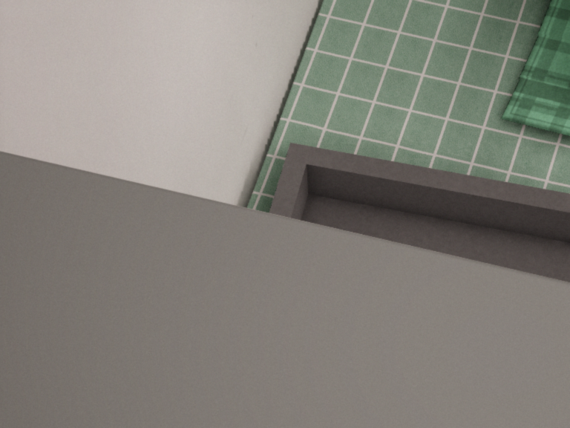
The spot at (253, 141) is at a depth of 2.3 m.
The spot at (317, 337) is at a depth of 0.9 m.
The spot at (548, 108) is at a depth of 2.3 m.
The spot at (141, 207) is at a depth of 0.9 m.
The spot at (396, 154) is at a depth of 2.3 m.
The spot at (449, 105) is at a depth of 2.3 m.
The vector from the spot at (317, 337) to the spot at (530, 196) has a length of 1.3 m.
